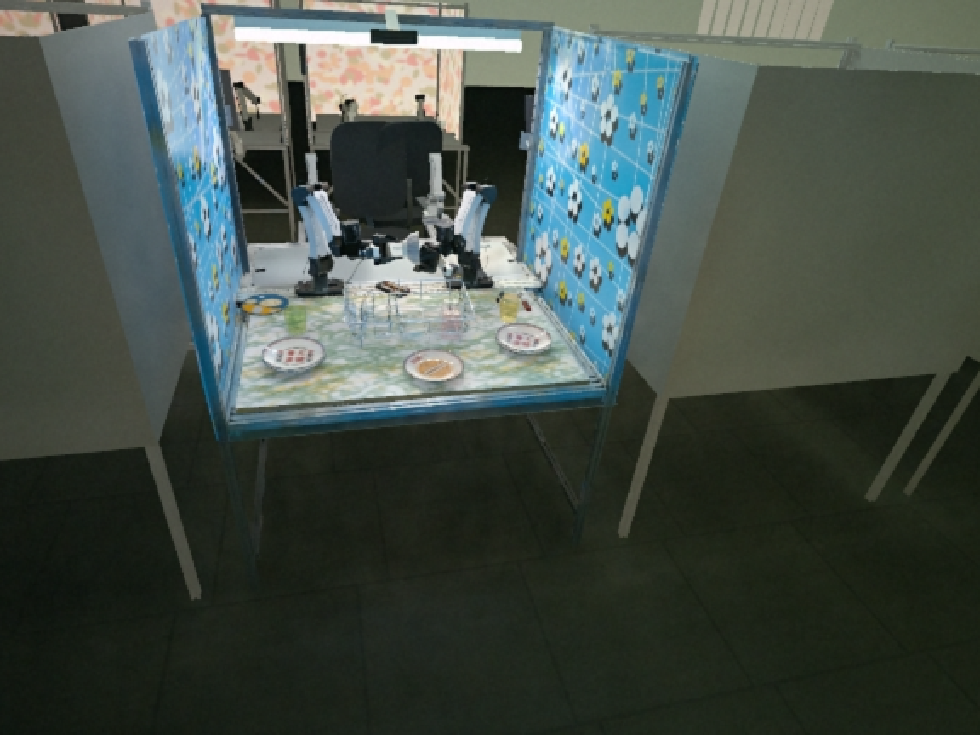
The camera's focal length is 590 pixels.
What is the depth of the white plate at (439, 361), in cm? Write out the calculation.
Real span: about 19.7 cm
Opposite edges: (403, 365), (464, 365)
Span in the image = 464 - 403 = 61 px
Depth = focal length * real span / span in the image = 590 * 19.7 / 61 = 190.5 cm
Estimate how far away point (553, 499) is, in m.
2.52
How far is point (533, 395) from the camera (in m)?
1.86
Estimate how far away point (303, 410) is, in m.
1.74
